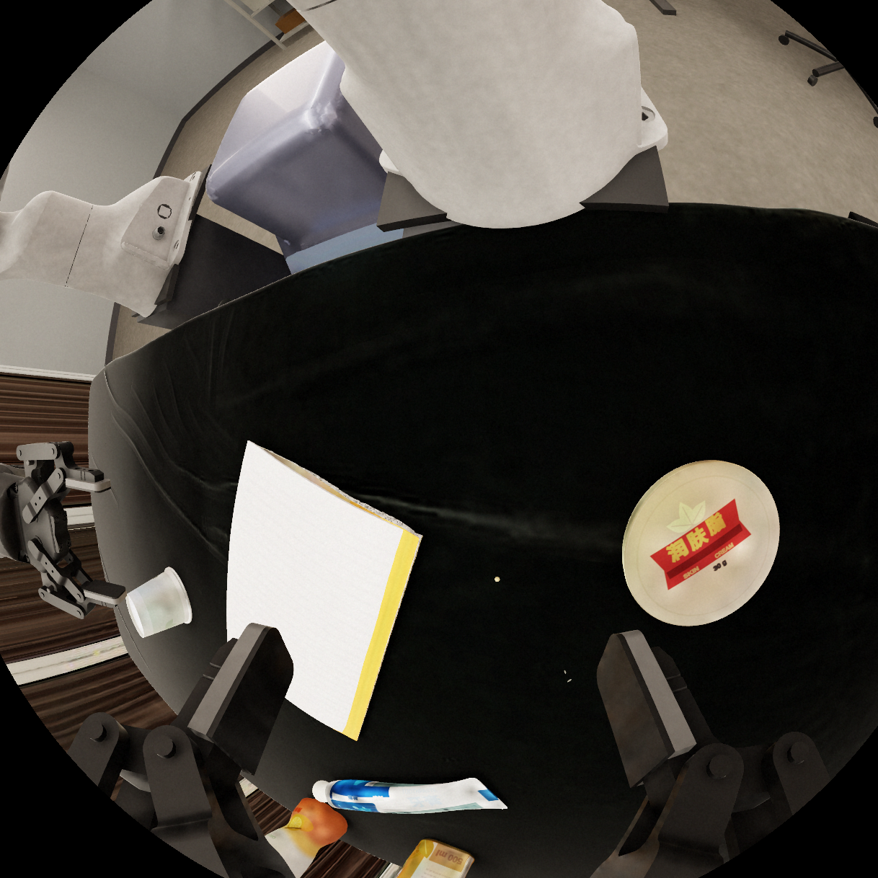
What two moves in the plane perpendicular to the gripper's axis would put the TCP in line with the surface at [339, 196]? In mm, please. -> left 132, up 233
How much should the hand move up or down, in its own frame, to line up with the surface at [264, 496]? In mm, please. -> down 28
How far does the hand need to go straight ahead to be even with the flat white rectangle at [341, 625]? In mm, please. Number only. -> 90
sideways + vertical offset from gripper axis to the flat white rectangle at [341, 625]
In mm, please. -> left 71, down 98
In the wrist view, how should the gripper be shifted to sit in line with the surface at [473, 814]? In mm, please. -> right 16, down 284
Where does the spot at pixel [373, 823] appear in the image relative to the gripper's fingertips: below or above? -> below
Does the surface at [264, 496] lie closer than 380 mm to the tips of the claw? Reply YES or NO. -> YES
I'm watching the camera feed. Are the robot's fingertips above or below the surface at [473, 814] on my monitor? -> above
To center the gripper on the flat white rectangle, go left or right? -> left
